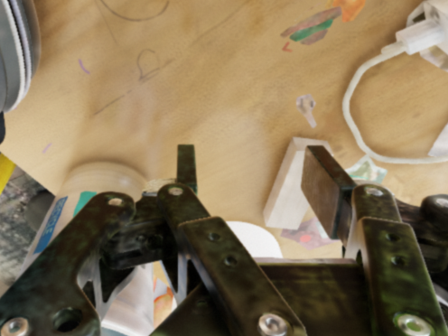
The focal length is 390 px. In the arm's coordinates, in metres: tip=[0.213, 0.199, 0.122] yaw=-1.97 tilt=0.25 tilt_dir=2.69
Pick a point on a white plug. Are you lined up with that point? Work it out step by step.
White plug: pixel (424, 39)
Where the gripper would land: (230, 75)
Offset right in the image ≈ 0.093 m
Offset up in the image ≈ 0.033 m
Image right, in the arm's axes = (cos(yaw), sin(yaw)) = (cos(-1.97), sin(-1.97)) = (-0.389, -0.921)
Image up, in the arm's axes = (-sin(yaw), cos(yaw)) = (0.921, -0.389)
Move = offset right · image right + offset up · image up = 0.093 · (-0.389, -0.921) + 0.033 · (0.921, -0.389) = (-0.006, -0.098) m
New position = tip + move = (0.213, 0.199) + (-0.006, -0.098) = (0.207, 0.101) m
Length of the move = √((-0.006)² + (-0.098)²) = 0.098 m
Lined up (within 0.02 m)? 0.098 ≥ 0.02, so no
